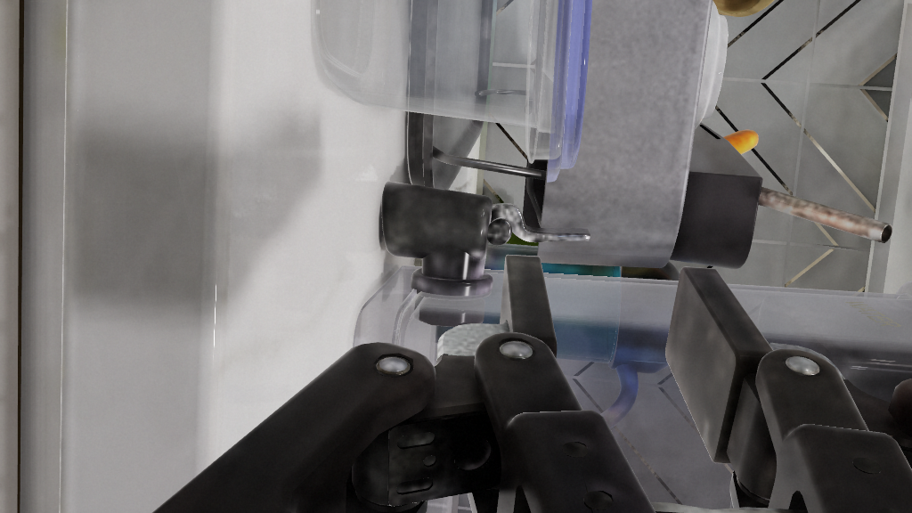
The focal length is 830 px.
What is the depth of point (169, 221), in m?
0.180
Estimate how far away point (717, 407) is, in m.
0.141
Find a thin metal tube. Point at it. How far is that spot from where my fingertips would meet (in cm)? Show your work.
Where the fingertips would meet: at (600, 302), depth ≈ 17.1 cm
Thin metal tube: at (795, 208), depth ≈ 36.0 cm
Ahead = object depth − fingertip depth = 36.0 − 17.1 = 18.9 cm
Right of the fingertips ≈ 11.7 cm
Down from the fingertips ≈ -3.0 cm
Total distance = √(ahead² + right² + down²) = √(18.9² + 11.7² + (-3.0)²) = 22.4 cm
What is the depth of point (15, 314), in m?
0.215
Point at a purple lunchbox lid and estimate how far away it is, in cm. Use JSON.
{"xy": [565, 81], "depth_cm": 19.7}
